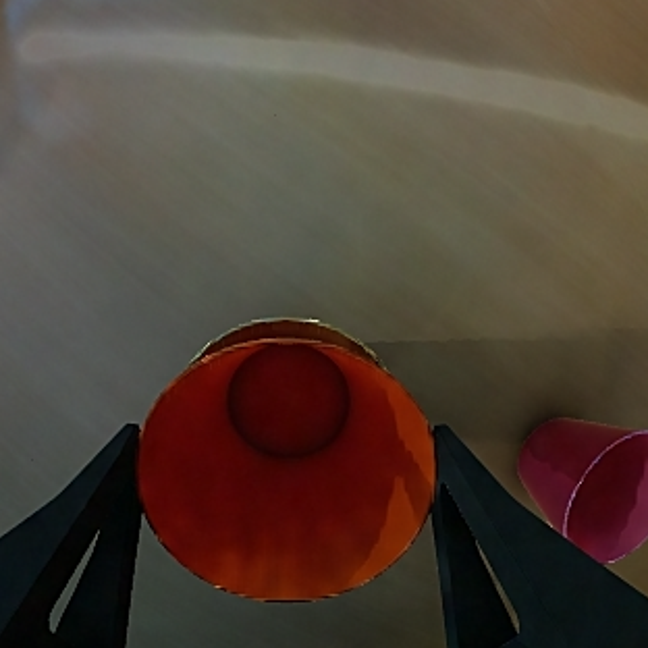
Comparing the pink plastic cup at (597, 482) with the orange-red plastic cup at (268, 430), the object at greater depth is the pink plastic cup.
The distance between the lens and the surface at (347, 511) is 15.1 centimetres.
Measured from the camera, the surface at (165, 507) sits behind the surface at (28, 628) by 6.5 centimetres.
